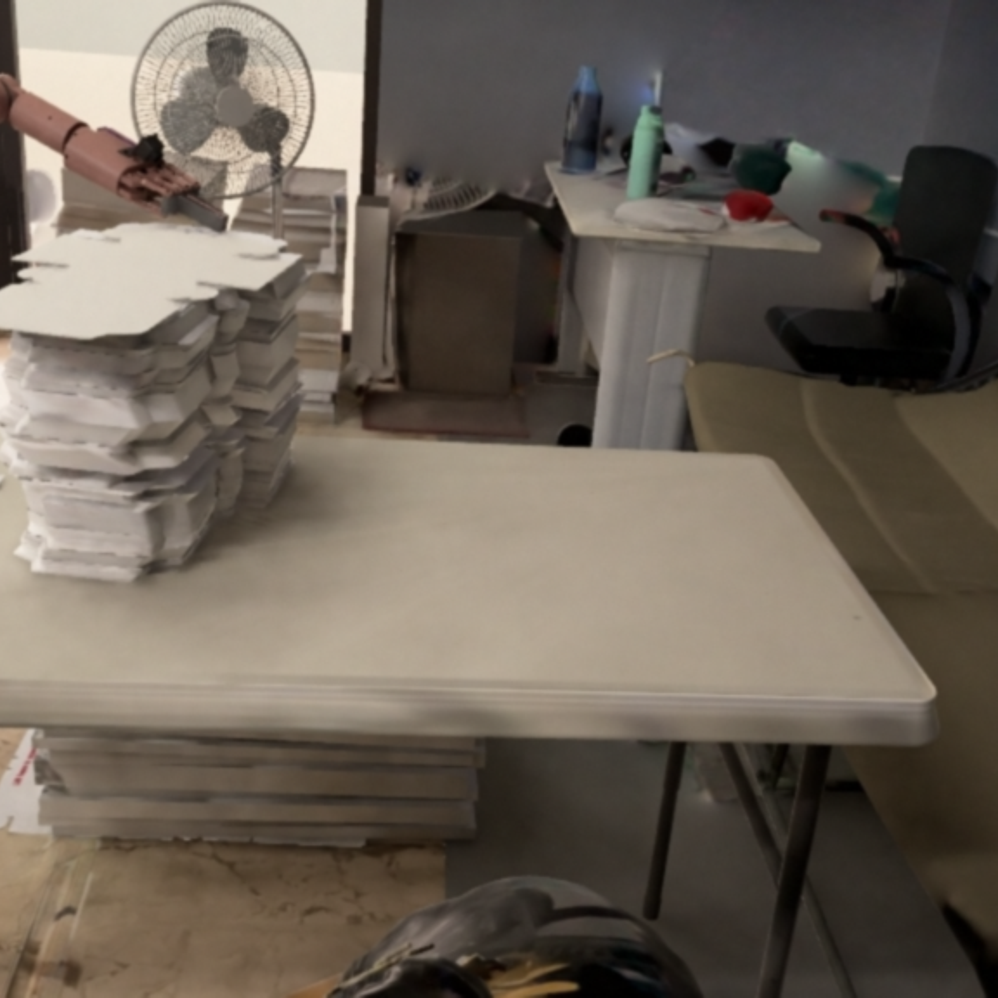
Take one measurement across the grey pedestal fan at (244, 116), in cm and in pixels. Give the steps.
Real size ~ 42.2 cm
Edge pixels: (130, 88), (309, 133)
Apparent size = sqrt((309 - 130)**2 + (133 - 88)**2) = 185 px
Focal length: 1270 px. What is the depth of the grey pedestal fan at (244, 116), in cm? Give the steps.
Distance from the camera = focal length * real size / apparent size = 1270 * 42.2 / 185 = 289.7 cm
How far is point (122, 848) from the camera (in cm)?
200.6
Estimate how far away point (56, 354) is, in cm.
116.2
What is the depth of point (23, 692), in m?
1.099
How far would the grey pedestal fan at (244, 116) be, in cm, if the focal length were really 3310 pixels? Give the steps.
Distance from the camera = focal length * real size / apparent size = 3310 * 42.2 / 185 = 755.0 cm
